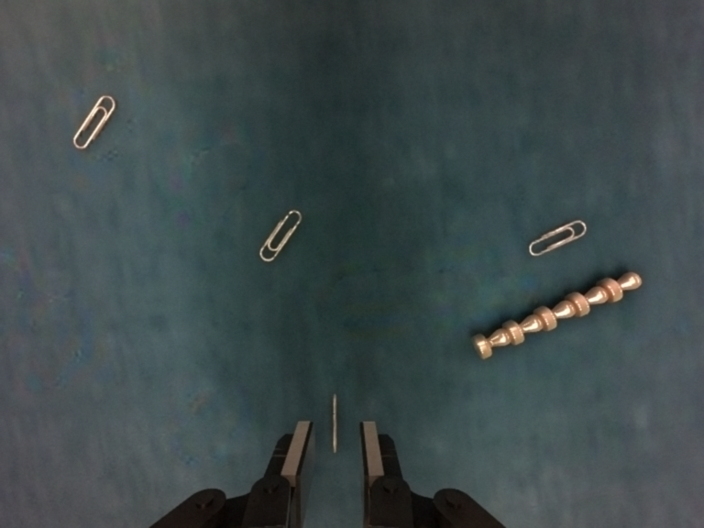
In the hand cam, gripper up or down to aim squarely at the beaded rod at pixel (x=613, y=288)?
up

In the end effector frame, what up/down move lines me up with the paper clip at pixel (x=92, y=113) in cm?
up: 14.6 centimeters

Compute the lateral displacement of point (x=522, y=118) from the center of the fingertips. Give it in cm.
right: 8.6 centimeters

I need to point straight at point (x=124, y=280). How much left/right, how much up/down in cm?
left: 10.4 centimeters and up: 6.8 centimeters

left/right distance from the fingertips to the paper clip at pixel (x=92, y=113)
Give it in cm.
left: 11.3 centimeters

Suppose you drive the end effector forward by 1 centimeter. Would you still come up short of point (x=674, y=115)?
yes

What's the sideways correction so the jaws line up with the beaded rod at pixel (x=613, y=288) in cm?
right: 12.4 centimeters

